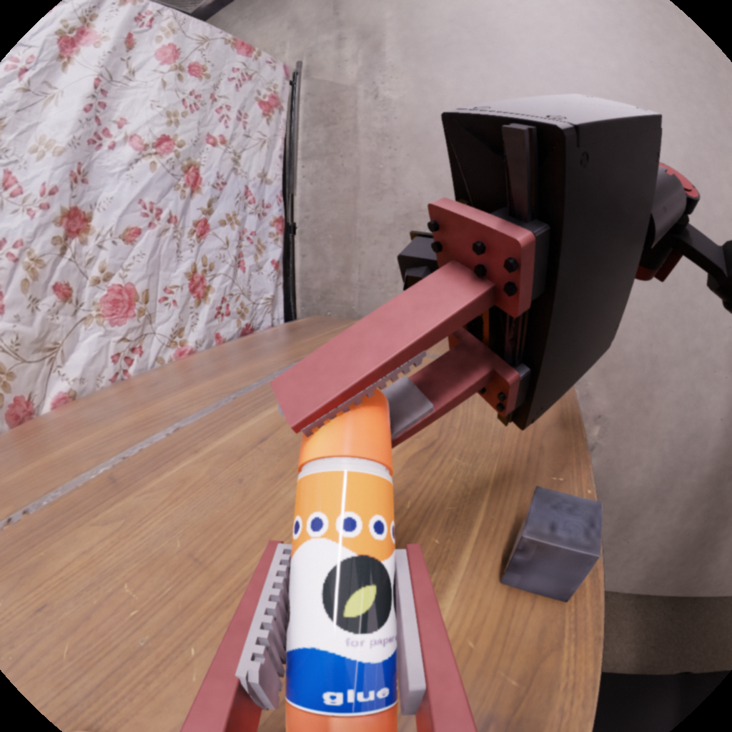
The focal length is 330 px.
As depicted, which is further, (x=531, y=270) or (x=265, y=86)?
(x=265, y=86)

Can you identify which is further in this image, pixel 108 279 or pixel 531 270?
pixel 108 279

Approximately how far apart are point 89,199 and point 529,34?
1.068 meters

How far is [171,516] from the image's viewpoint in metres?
0.227

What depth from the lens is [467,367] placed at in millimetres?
122

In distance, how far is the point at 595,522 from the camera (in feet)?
0.509

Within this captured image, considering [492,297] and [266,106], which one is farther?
[266,106]

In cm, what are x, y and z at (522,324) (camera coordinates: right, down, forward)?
(5.3, -1.4, 10.2)

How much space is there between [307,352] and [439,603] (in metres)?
0.547

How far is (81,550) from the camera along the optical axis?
0.166 metres

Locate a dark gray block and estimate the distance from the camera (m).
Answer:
(548, 571), 0.152 m

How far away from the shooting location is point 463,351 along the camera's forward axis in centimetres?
12.8

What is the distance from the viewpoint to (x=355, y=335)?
9.4 cm

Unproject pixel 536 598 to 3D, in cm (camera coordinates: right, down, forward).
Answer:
(11.3, 15.4, 15.8)

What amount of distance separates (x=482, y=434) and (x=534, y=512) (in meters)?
0.191

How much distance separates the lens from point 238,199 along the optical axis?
0.700 metres

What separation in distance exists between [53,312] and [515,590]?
0.689m

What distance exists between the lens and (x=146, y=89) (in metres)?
0.381
